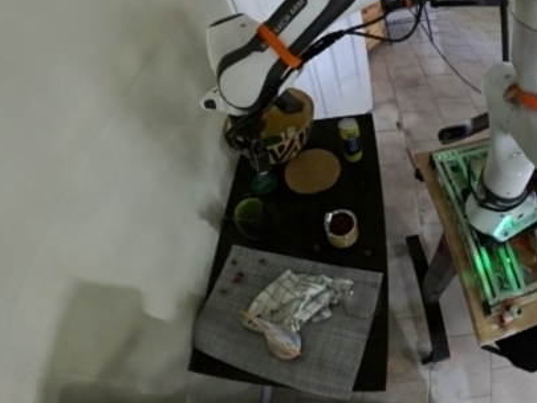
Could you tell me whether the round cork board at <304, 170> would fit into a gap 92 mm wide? No
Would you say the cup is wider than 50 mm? Yes
